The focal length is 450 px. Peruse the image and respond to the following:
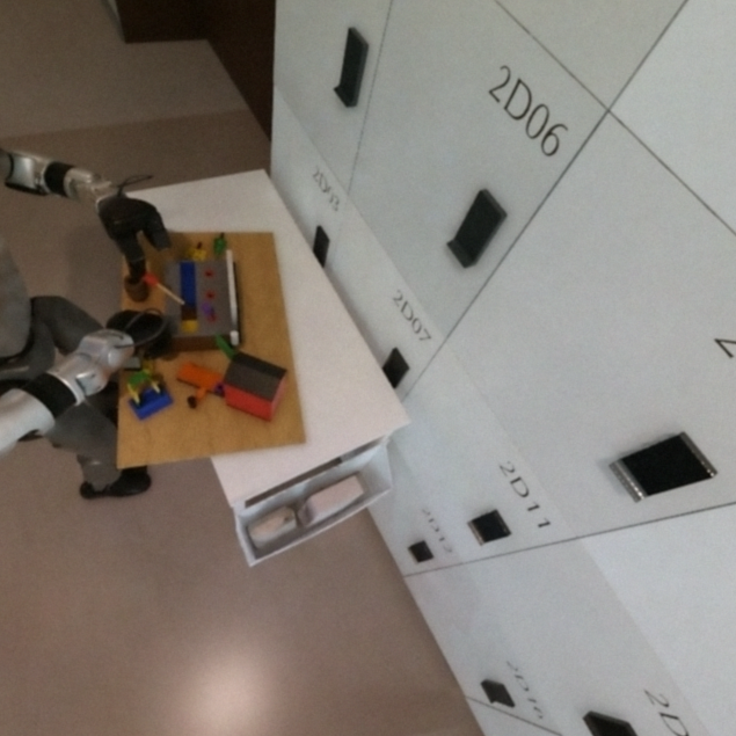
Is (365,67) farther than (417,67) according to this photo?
Yes

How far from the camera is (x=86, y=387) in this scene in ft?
2.08

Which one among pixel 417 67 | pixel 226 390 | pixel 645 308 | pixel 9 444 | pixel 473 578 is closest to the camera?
pixel 645 308

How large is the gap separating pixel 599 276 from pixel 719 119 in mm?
174

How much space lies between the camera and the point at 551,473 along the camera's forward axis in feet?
2.27

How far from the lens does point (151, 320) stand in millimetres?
753

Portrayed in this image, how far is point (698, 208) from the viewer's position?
40.2 cm

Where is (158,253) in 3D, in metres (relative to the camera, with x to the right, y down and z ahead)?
(-0.474, -0.259, 1.014)

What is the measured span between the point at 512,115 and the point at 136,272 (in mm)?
619

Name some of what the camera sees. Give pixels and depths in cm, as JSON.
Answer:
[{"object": "locker door", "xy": [320, 48], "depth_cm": 83.5}, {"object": "blue container", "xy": [157, 403], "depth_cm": 84.1}, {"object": "pale box", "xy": [312, 512], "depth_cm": 98.1}]

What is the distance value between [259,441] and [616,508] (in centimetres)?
60.5

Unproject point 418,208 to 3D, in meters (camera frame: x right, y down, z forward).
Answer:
(0.085, -0.266, 0.747)

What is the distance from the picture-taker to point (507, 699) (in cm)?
110.7

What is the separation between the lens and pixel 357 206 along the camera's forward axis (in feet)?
3.02

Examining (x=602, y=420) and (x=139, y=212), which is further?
(x=139, y=212)

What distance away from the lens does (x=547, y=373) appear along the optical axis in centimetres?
62.8

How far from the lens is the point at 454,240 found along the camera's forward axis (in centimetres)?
68.1

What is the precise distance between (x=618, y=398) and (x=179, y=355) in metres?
0.78
